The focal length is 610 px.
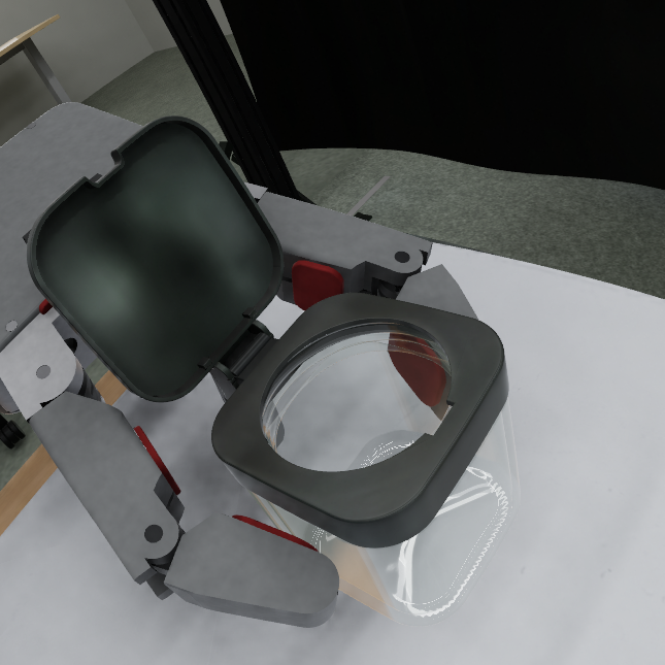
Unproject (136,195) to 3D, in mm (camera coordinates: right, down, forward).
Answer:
(-56, -42, 173)

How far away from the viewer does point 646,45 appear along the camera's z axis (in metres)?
1.22

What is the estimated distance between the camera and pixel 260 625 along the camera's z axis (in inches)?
9.07

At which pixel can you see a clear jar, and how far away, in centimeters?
[363, 460], 24.8 centimeters

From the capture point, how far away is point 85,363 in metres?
0.25

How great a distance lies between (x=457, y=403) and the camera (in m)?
0.16

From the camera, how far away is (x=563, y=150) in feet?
4.91

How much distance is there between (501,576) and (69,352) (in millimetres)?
184

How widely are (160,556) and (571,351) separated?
0.707 ft

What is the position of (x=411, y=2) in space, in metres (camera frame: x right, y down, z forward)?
(0.231, -0.882, 1.482)

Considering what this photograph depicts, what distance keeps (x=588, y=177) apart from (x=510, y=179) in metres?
0.21

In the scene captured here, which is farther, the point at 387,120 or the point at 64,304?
the point at 387,120

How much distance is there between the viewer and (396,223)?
1.59 meters

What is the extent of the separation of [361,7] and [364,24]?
0.176ft

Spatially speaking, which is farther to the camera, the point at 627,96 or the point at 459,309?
the point at 627,96

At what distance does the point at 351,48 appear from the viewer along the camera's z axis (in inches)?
69.05

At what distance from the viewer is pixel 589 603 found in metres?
0.20

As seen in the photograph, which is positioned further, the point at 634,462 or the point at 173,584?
the point at 634,462
